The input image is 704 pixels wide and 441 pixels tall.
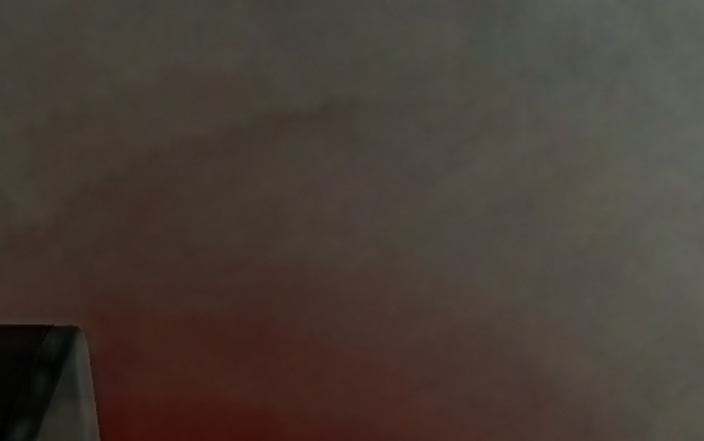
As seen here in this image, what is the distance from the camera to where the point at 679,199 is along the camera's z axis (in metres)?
0.175

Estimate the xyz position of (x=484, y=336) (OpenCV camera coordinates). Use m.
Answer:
(0.015, 0.013, 0.183)

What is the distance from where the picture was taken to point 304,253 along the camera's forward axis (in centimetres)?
17.5

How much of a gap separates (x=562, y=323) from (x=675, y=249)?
15 mm

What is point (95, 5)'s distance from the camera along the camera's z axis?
0.159 metres

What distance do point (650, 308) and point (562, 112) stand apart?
0.027 metres

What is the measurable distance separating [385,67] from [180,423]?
49 mm

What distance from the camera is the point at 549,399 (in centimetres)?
18.8

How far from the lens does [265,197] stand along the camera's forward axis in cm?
17.1

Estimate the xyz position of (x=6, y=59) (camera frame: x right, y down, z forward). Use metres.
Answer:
(-0.034, -0.016, 0.161)

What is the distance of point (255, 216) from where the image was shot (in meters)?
0.173

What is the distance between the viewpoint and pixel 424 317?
0.593 ft

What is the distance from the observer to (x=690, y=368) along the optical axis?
0.613ft

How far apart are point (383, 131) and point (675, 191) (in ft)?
0.106

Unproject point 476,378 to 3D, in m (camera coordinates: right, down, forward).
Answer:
(0.014, 0.018, 0.185)

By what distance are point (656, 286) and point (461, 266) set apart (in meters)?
0.022

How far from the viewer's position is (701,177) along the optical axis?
17.4 centimetres
